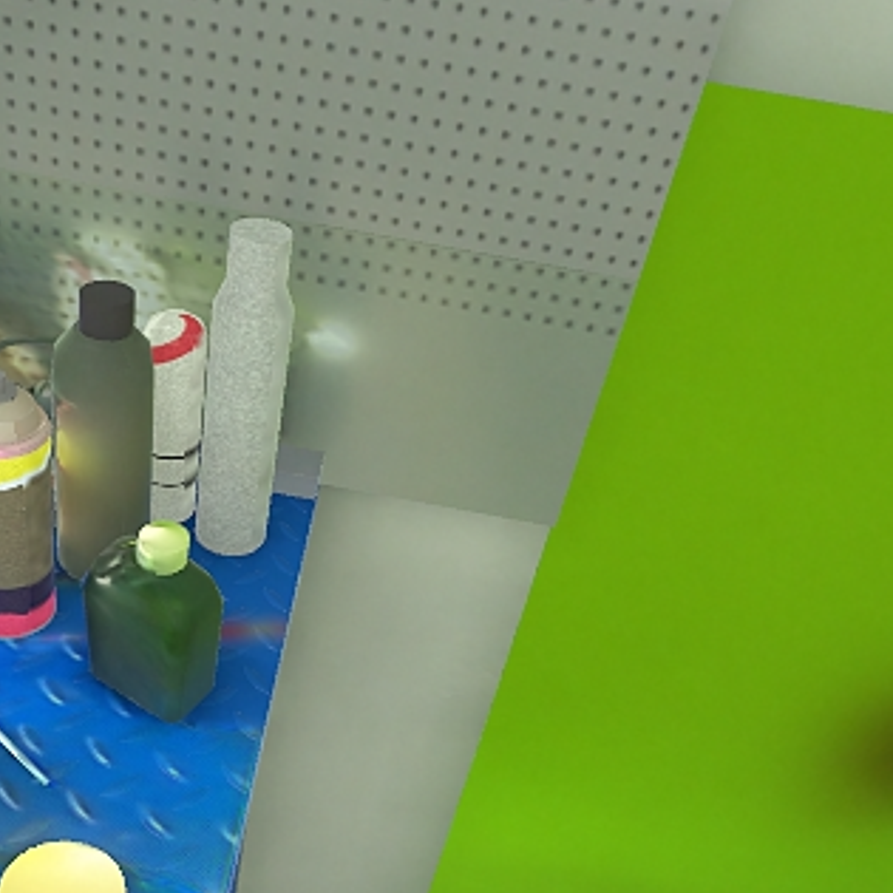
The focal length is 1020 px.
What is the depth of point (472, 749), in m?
1.14
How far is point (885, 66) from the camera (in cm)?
70.3
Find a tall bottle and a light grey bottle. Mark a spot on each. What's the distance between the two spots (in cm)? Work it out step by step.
Tall bottle: at (94, 463), depth ≈ 72.5 cm
Light grey bottle: at (233, 406), depth ≈ 76.2 cm
Difference across the image ≈ 10.4 cm
Depth difference = 76.2 - 72.5 = 3.7 cm
Total distance = √(difference across the image² + depth difference²) = √(10.4² + 3.7²) = 11.0 cm
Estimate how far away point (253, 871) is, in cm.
132.2
